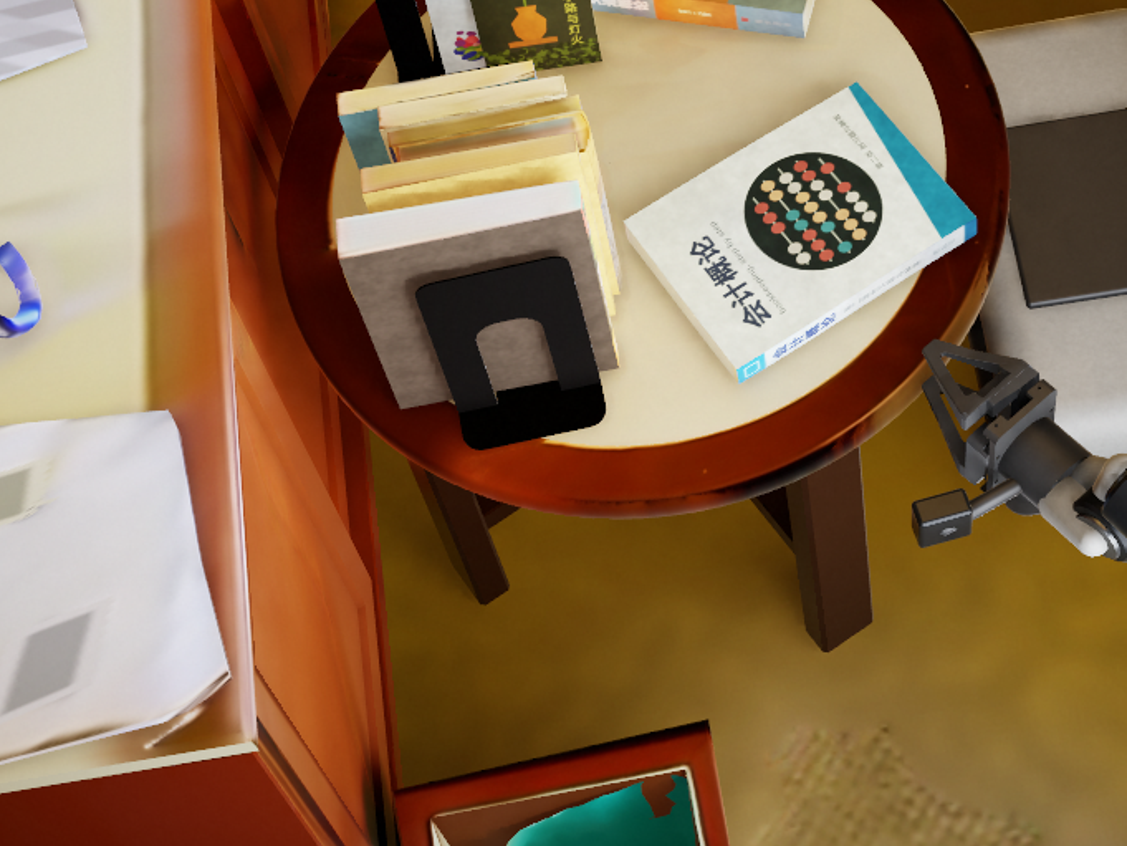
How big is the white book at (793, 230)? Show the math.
Physical size ≈ 23.5 cm
Edge pixels: (678, 304), (918, 152)
Apparent size = √((918 − 678)² + (304 − 152)²) = 284 px
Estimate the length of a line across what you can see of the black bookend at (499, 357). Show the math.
Physical size ≈ 11.7 cm
Edge pixels: (443, 371), (589, 335)
Apparent size = √((589 − 443)² + (371 − 335)²) = 150 px
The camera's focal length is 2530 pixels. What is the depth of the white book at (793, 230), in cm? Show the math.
Depth = focal length × physical size / apparent size = 2530 × 23.5 / 284 = 209.3 cm
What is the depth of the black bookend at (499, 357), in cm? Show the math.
Depth = focal length × physical size / apparent size = 2530 × 11.7 / 150 = 197.3 cm
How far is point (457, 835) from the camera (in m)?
2.102
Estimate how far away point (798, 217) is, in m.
2.035
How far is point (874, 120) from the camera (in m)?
2.068
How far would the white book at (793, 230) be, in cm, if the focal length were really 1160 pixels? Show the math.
Depth = focal length × physical size / apparent size = 1160 × 23.5 / 284 = 96.0 cm
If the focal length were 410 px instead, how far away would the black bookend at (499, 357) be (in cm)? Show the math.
Depth = focal length × physical size / apparent size = 410 × 11.7 / 150 = 32.0 cm
